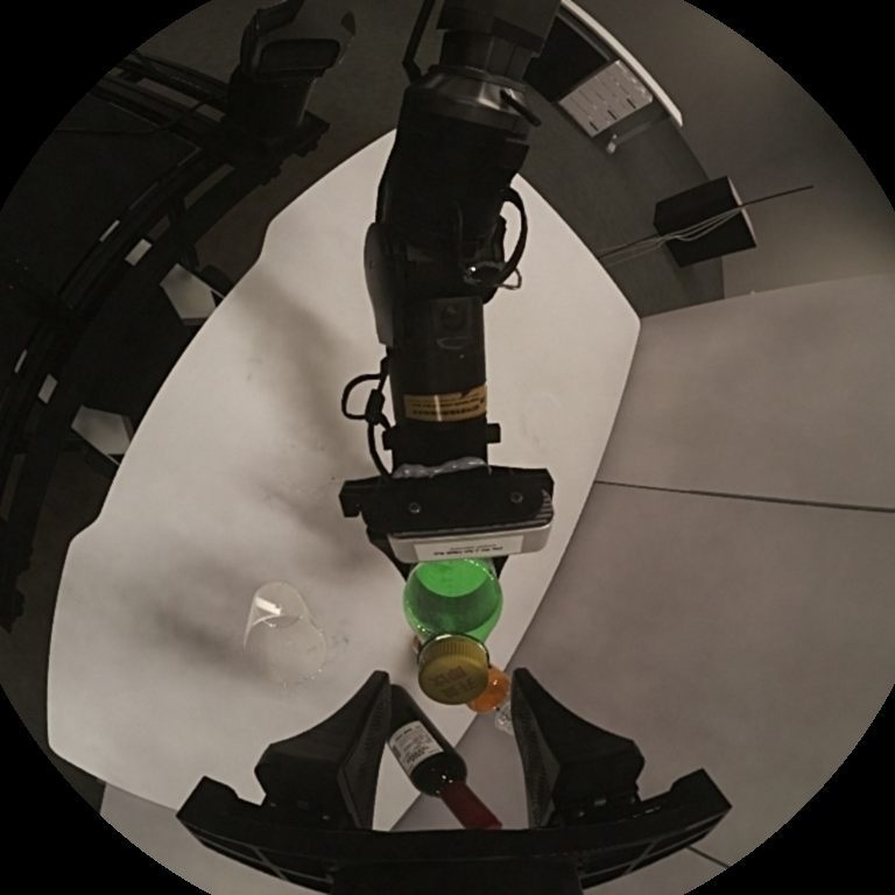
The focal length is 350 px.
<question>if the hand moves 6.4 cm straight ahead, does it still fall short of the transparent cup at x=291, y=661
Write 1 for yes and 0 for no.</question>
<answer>1</answer>
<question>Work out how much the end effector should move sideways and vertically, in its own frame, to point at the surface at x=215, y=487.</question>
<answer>22.8 cm to the left, then 5.9 cm up</answer>
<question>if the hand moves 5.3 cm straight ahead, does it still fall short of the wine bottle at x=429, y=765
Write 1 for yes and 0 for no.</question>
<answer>1</answer>
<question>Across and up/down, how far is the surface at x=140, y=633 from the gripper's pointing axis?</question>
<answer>32.9 cm to the left, then 9.9 cm down</answer>
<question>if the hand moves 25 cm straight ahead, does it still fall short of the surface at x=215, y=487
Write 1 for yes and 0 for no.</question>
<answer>0</answer>
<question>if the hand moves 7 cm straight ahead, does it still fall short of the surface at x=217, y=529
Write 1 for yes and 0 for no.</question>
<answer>1</answer>
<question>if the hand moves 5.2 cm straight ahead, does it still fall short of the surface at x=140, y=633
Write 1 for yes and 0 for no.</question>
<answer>1</answer>
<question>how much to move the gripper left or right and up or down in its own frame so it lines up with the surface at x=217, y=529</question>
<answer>22.9 cm to the left, then 1.7 cm up</answer>
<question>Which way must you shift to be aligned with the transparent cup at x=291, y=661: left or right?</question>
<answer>left</answer>
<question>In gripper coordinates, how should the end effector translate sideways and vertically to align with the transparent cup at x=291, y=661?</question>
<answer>14.7 cm to the left, then 10.1 cm down</answer>
